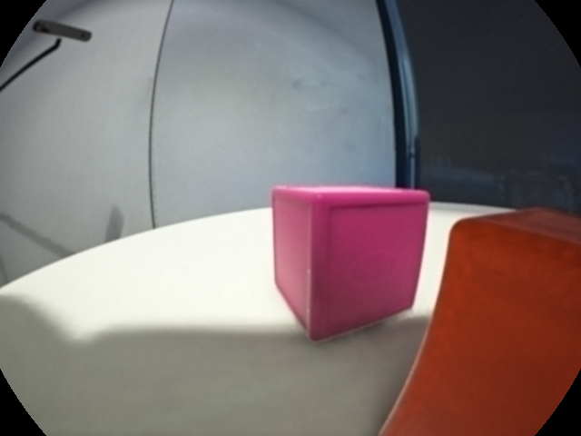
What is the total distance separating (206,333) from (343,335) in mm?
52

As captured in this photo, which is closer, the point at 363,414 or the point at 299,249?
the point at 363,414

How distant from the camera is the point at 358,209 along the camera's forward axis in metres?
0.067

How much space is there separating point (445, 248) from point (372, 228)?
148 millimetres

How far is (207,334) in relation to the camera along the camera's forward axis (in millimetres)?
75

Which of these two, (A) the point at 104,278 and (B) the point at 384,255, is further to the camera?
(A) the point at 104,278

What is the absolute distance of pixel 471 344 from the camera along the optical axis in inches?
0.70

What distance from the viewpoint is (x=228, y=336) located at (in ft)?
0.246

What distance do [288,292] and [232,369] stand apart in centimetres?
4.3

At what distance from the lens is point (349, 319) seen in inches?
2.92

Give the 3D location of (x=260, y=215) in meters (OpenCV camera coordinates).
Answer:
(-0.048, -0.004, 0.351)

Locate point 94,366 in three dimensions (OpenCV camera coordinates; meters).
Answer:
(-0.067, 0.051, 0.044)

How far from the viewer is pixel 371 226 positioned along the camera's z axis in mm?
70

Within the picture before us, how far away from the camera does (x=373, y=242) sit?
0.235ft

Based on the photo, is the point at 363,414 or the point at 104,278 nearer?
the point at 363,414

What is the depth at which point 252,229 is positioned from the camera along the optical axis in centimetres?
25.6

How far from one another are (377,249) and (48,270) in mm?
227
